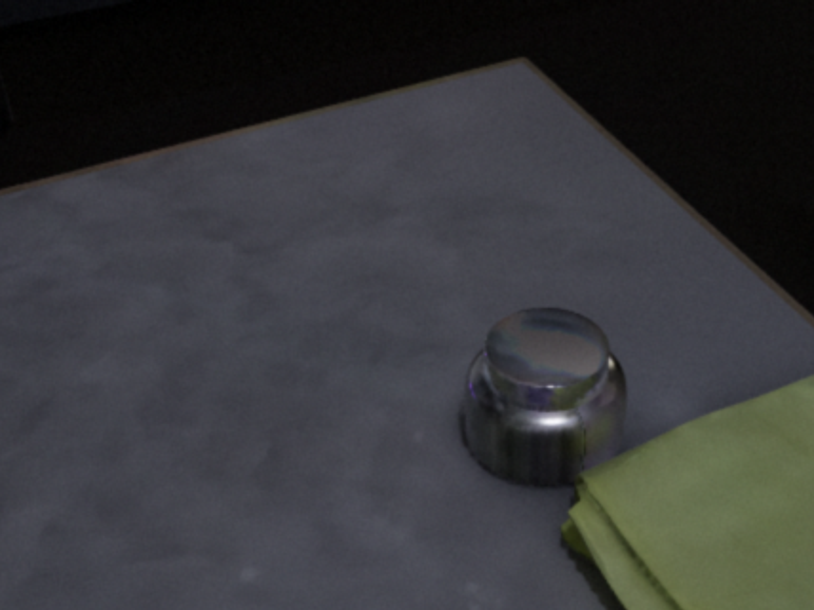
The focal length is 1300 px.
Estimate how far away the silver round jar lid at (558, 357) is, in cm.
62.4
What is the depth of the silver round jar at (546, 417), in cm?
64.2
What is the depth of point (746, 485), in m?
0.602
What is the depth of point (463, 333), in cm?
74.0
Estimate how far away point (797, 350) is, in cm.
71.5
